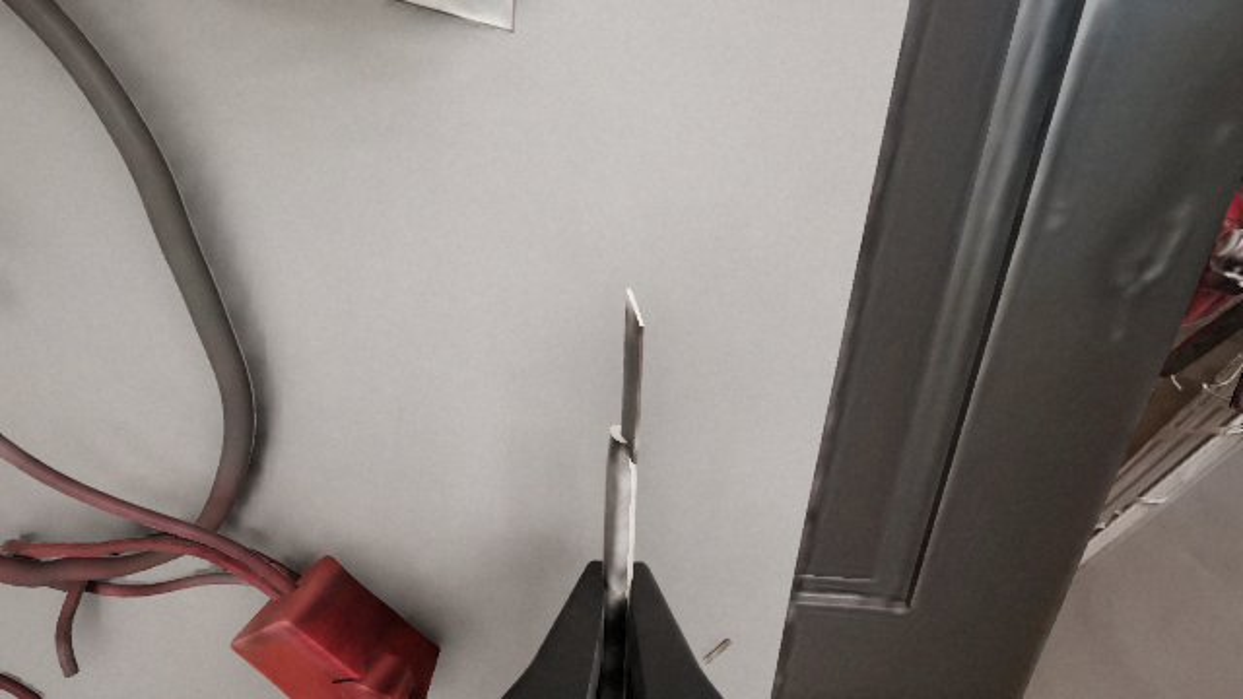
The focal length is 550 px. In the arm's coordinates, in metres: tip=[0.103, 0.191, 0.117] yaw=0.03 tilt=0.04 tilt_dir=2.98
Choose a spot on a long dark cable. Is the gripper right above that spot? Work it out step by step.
Long dark cable: at (173, 216)
Spot straight below the gripper: (626, 468)
Gap right in the image ≈ -0.089 m
Gap up in the image ≈ 0.060 m
Image right, in the arm's axes = (cos(yaw), sin(yaw)) = (cos(0.03), sin(0.03)) = (1.000, 0.030)
Image up, in the arm's axes = (-sin(yaw), cos(yaw)) = (-0.030, 1.000)
Move = gap right * image right + gap up * image up = -0.089 * (1.000, 0.030) + 0.060 * (-0.030, 1.000) = (-0.091, 0.057) m
Target = tip + move = (0.103, 0.191) + (-0.091, 0.057) = (0.012, 0.248) m
Distance to move = sqrt((-0.091)^2 + 0.057^2) = 0.107 m
Lined up (within 0.02 m)? 0.107 >= 0.02, so no
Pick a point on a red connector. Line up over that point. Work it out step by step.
Red connector: at (309, 626)
Spot straight below the gripper: (626, 468)
Gap right in the image ≈ -0.074 m
Gap up in the image ≈ -0.034 m
Image right, in the arm's axes = (cos(yaw), sin(yaw)) = (cos(0.03), sin(0.03)) = (1.000, 0.030)
Image up, in the arm's axes = (-sin(yaw), cos(yaw)) = (-0.030, 1.000)
Move = gap right * image right + gap up * image up = -0.074 * (1.000, 0.030) + (-0.034) * (-0.030, 1.000) = (-0.073, -0.036) m
Target = tip + move = (0.103, 0.191) + (-0.073, -0.036) = (0.030, 0.155) m
Distance to move = sqrt((-0.073)^2 + (-0.036)^2) = 0.081 m
Lined up before moving (within 0.02 m)? 0.081 >= 0.02, so no
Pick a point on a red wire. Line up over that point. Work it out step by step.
Red wire: at (216, 577)
Spot straight below the gripper: (626, 468)
Gap right in the image ≈ -0.111 m
Gap up in the image ≈ -0.039 m
Image right, in the arm's axes = (cos(yaw), sin(yaw)) = (cos(0.03), sin(0.03)) = (1.000, 0.030)
Image up, in the arm's axes = (-sin(yaw), cos(yaw)) = (-0.030, 1.000)
Move = gap right * image right + gap up * image up = -0.111 * (1.000, 0.030) + (-0.039) * (-0.030, 1.000) = (-0.110, -0.042) m
Target = tip + move = (0.103, 0.191) + (-0.110, -0.042) = (-0.007, 0.149) m
Distance to move = sqrt((-0.110)^2 + (-0.042)^2) = 0.118 m
Lined up before moving (within 0.02 m)? 0.118 >= 0.02, so no
